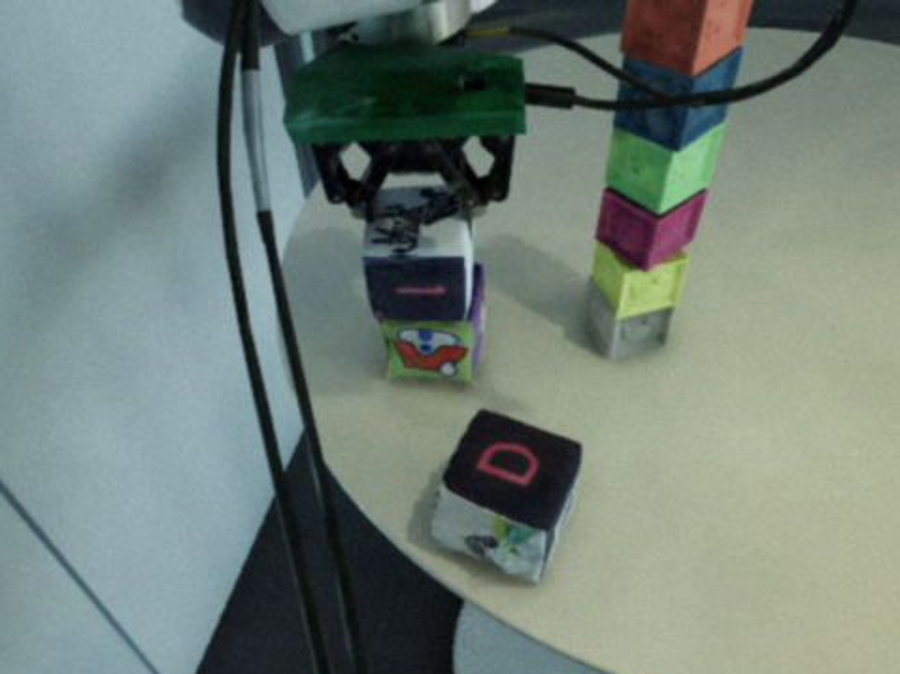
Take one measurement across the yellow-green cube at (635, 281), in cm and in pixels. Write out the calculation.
Physical size ≈ 7.4 cm
Opposite edges: (592, 278), (680, 286)
Size in the image = sqrt((680 - 592)^2 + (286 - 278)^2) = 88 px
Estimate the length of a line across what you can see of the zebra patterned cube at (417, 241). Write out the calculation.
Physical size ≈ 10.4 cm
Opposite edges: (417, 187), (417, 320)
Size in the image = 320 - 187 = 133 px
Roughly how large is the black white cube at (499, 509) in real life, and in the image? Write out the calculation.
Physical size ≈ 10.2 cm
Opposite edges: (480, 558), (533, 425)
Size in the image = sqrt((533 - 480)^2 + (558 - 425)^2) = 143 px
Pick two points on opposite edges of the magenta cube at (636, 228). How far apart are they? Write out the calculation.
Physical size ≈ 7.7 cm
Opposite edges: (596, 228), (695, 230)
Size in the image = sqrt((695 - 596)^2 + (230 - 228)^2) = 99 px
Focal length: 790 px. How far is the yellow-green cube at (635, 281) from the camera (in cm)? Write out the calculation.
Depth = focal length * physical size / size in the image = 790 * 7.4 / 88 = 66.4 cm
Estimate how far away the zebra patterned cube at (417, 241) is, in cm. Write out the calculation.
Depth = focal length * physical size / size in the image = 790 * 10.4 / 133 = 61.8 cm
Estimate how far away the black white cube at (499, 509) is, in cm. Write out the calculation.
Depth = focal length * physical size / size in the image = 790 * 10.2 / 143 = 56.3 cm
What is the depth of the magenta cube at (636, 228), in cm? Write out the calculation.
Depth = focal length * physical size / size in the image = 790 * 7.7 / 99 = 61.4 cm
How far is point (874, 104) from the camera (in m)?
0.913
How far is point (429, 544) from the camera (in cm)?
60.9
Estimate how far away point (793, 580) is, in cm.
55.7
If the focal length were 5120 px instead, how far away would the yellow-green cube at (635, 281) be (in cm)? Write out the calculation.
Depth = focal length * physical size / size in the image = 5120 * 7.4 / 88 = 430.5 cm
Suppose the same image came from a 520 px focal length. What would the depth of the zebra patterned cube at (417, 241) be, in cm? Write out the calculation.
Depth = focal length * physical size / size in the image = 520 * 10.4 / 133 = 40.7 cm
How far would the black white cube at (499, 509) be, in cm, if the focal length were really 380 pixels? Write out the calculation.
Depth = focal length * physical size / size in the image = 380 * 10.2 / 143 = 27.1 cm
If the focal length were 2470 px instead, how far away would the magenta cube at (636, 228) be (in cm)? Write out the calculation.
Depth = focal length * physical size / size in the image = 2470 * 7.7 / 99 = 192.1 cm
